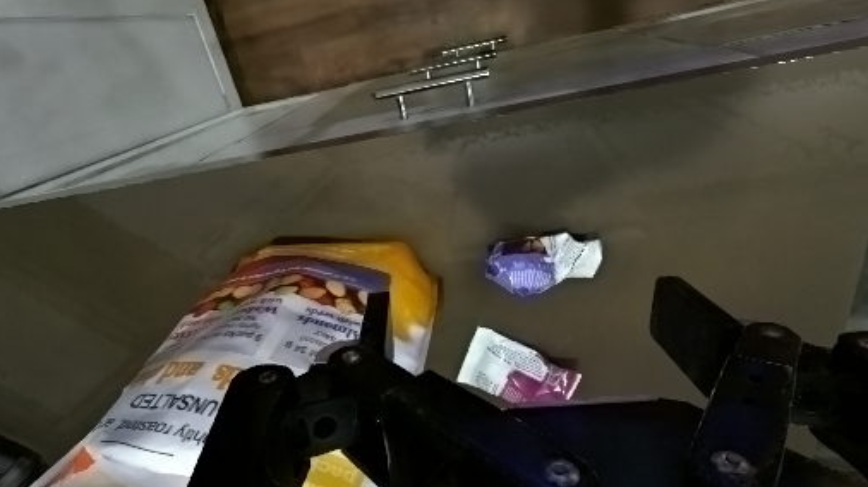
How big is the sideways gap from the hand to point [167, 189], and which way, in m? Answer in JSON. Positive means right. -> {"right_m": -0.279}
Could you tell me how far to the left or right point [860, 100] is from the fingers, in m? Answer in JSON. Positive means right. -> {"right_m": 0.304}
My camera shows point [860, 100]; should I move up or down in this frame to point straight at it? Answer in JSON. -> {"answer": "up"}
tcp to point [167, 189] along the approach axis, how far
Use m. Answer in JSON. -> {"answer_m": 0.325}
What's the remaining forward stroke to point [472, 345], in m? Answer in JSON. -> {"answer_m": 0.288}
